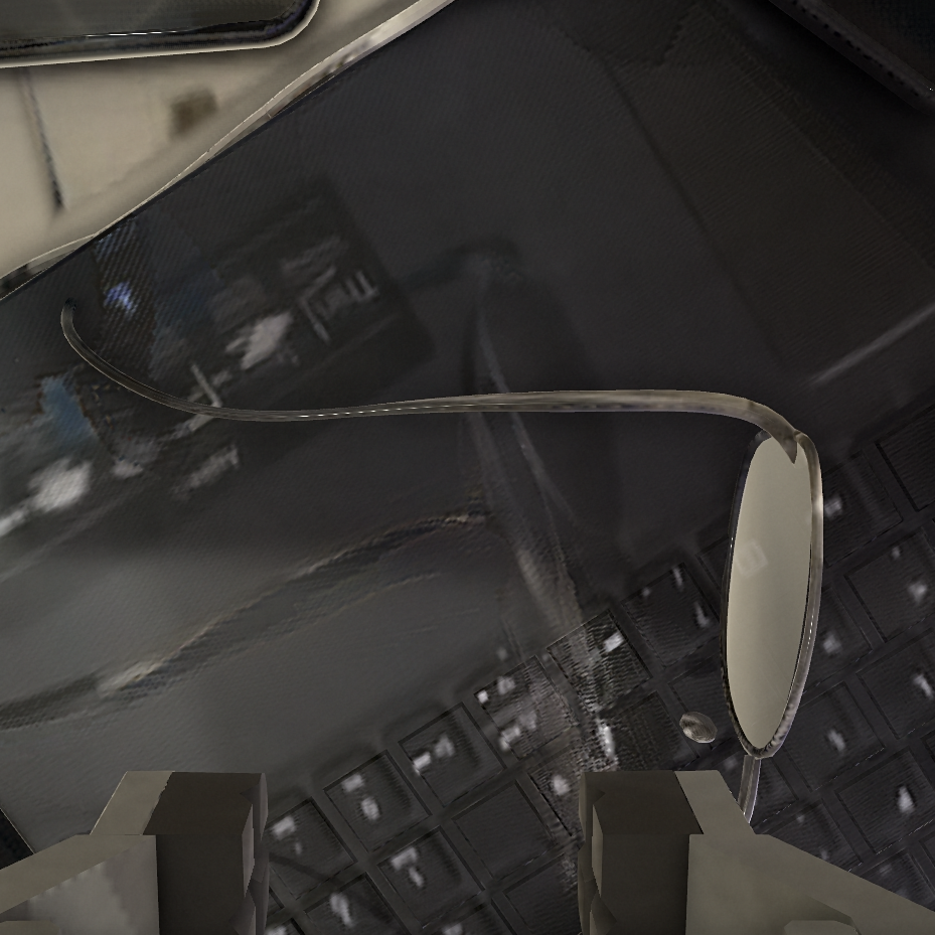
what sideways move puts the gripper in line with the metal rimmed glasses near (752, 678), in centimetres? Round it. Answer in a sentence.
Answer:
The lateral offset of the metal rimmed glasses near (752, 678) from the gripper fingertips is 5 centimetres to the right.
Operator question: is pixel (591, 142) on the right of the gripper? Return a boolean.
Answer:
True
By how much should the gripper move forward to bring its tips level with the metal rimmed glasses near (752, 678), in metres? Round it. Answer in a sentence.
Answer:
Only counting the approach direction, the metal rimmed glasses near (752, 678) is forward of the fingertip plane by 0.07 metres.
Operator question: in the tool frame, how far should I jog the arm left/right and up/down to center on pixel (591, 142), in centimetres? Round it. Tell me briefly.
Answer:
Go 3 centimetres to the right and 8 centimetres up.
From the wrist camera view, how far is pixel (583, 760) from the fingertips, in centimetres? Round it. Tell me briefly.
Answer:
Pixel (583, 760) sits 10 centimetres from the gripper's fingertips.
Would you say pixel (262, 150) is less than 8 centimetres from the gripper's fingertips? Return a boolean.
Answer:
False
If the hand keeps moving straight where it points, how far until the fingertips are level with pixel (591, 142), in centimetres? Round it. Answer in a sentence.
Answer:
Depth-wise, along the approach, pixel (591, 142) lies in front of the fingers by 9 centimetres.
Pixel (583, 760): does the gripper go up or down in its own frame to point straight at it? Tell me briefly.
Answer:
Move the gripper down.
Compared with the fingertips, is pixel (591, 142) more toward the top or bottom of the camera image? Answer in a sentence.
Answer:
Pixel (591, 142) is closer to the top edge than the fingertips.
